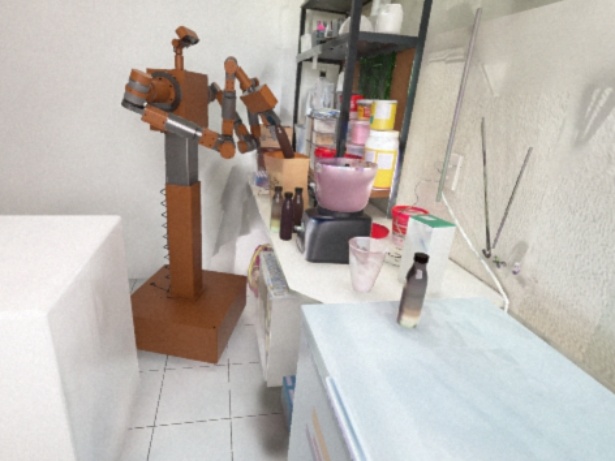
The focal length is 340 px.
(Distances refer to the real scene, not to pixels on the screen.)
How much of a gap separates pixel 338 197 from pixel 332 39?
0.838 metres

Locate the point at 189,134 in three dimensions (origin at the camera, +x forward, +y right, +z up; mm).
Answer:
(1298, -468, 375)

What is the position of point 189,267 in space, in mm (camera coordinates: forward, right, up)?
(1770, -633, -196)

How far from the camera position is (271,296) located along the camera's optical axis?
59.00 inches

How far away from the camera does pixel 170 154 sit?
1574 mm

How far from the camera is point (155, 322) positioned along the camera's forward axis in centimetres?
165.6

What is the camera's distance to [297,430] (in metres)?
0.913

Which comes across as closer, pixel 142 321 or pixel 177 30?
pixel 177 30

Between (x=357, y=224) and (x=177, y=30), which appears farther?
(x=177, y=30)

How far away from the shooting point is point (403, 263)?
104.0cm

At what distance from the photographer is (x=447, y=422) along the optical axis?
0.596m

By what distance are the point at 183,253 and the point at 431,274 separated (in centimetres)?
124.9

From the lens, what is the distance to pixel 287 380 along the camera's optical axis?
61.36 inches

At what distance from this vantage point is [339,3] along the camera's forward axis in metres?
1.906

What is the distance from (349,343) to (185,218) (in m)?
1.197

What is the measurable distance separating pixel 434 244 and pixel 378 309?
0.769 ft

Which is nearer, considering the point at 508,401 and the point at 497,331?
the point at 508,401
